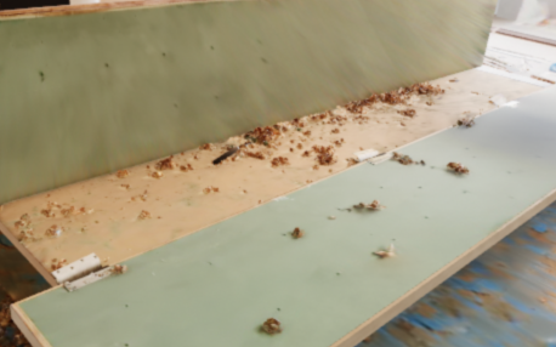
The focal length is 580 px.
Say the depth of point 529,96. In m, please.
It's about 2.24 m away.

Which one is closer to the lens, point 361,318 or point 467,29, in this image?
The nearer one is point 361,318.

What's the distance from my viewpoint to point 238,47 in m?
1.63 m.

